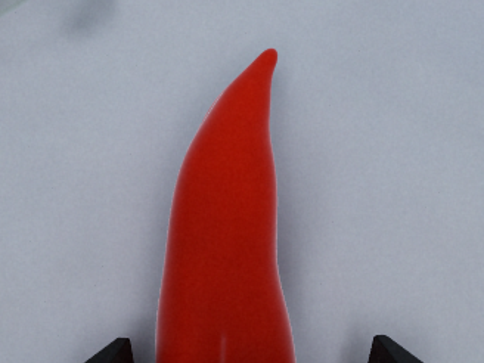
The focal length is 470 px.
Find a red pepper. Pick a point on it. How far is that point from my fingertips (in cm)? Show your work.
Where the fingertips would meet: pixel (250, 359), depth ≈ 11.0 cm
Red pepper: pixel (229, 338), depth ≈ 9.5 cm
Forward = object depth - fingertip depth = 9.5 - 11.0 = -1.5 cm
Right of the fingertips ≈ -0.4 cm
Down from the fingertips ≈ -1.0 cm
Distance = √(forward² + right² + down²) = √((-1.5)² + (-0.4)² + (-1.0)²) = 1.8 cm
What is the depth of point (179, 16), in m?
0.176
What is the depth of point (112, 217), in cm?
14.8
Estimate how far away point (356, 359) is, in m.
0.134
